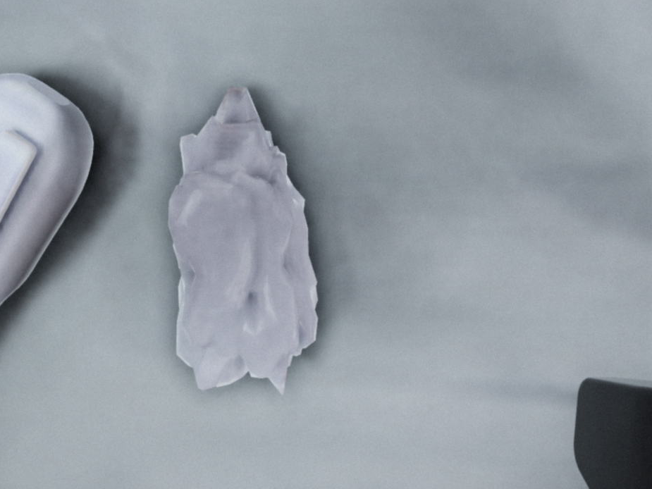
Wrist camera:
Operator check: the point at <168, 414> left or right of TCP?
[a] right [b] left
b
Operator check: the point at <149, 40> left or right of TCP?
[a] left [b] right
a
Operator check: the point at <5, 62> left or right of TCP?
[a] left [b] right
a
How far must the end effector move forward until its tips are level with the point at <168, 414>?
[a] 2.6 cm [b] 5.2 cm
b
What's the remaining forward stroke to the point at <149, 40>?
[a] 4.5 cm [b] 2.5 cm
a
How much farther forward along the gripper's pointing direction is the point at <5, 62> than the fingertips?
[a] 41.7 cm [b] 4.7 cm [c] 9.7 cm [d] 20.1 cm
b
